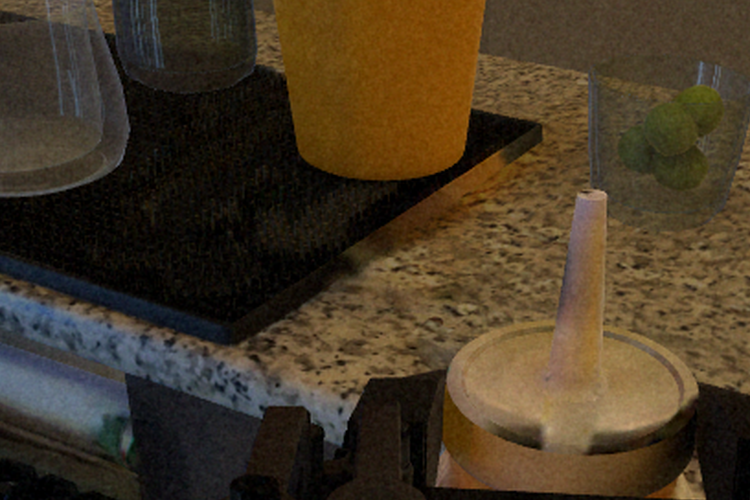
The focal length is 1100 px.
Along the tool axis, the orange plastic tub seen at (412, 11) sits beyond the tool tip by 32.4 centimetres.
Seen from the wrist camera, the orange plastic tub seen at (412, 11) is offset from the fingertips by 6.5 centimetres to the left.
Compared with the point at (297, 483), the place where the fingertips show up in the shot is higher.
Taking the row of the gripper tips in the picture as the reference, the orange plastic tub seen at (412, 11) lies above it.
